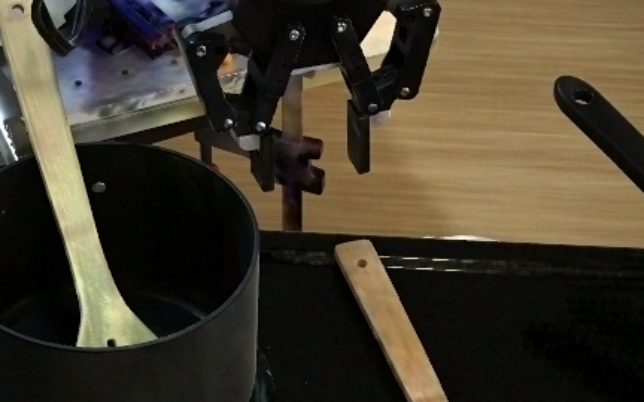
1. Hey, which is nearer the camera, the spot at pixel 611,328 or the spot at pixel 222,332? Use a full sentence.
Of the spot at pixel 611,328 and the spot at pixel 222,332, the camera is closer to the spot at pixel 222,332.
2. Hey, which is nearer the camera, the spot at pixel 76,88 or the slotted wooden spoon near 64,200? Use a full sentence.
Of the spot at pixel 76,88 and the slotted wooden spoon near 64,200, the camera is closer to the slotted wooden spoon near 64,200.
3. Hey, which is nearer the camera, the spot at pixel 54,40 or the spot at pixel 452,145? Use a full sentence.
Of the spot at pixel 54,40 and the spot at pixel 452,145, the camera is closer to the spot at pixel 54,40.
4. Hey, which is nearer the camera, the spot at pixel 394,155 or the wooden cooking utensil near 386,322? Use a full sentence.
Of the spot at pixel 394,155 and the wooden cooking utensil near 386,322, the camera is closer to the wooden cooking utensil near 386,322.
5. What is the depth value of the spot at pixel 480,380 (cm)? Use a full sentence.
The distance between the lens and the spot at pixel 480,380 is 128 cm.
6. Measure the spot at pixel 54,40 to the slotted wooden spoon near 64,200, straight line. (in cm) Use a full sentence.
Measured in 3D, the distance from the spot at pixel 54,40 to the slotted wooden spoon near 64,200 is 10 cm.
